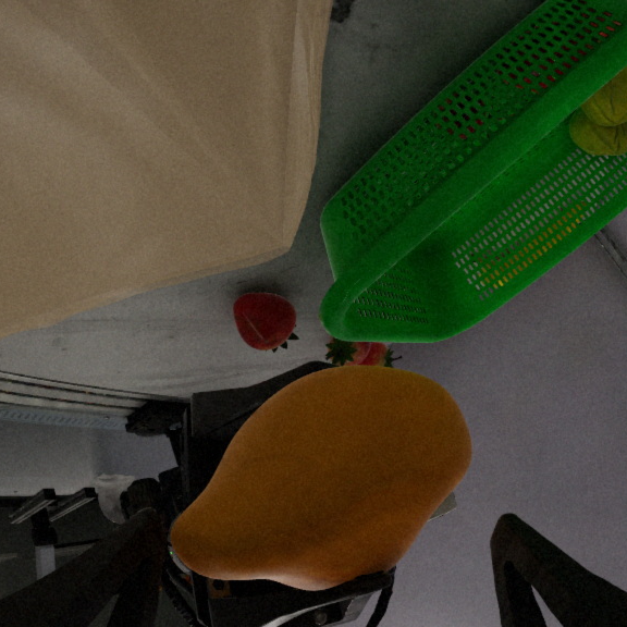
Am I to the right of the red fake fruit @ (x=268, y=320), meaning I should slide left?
yes
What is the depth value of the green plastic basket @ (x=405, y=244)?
224 millimeters
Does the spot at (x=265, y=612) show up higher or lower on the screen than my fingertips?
lower
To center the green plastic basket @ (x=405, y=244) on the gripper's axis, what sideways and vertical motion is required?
right 44 millimeters, up 42 millimeters
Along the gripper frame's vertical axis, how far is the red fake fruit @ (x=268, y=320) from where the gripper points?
down 56 millimeters
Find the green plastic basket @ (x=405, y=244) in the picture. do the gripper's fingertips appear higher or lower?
lower
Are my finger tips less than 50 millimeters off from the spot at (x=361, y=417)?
yes
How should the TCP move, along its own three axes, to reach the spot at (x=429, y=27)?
right 64 millimeters, up 184 millimeters, forward 195 millimeters
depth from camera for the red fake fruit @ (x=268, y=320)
376 millimeters
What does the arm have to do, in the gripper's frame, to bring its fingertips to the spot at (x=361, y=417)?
right 9 millimeters, up 30 millimeters, forward 13 millimeters
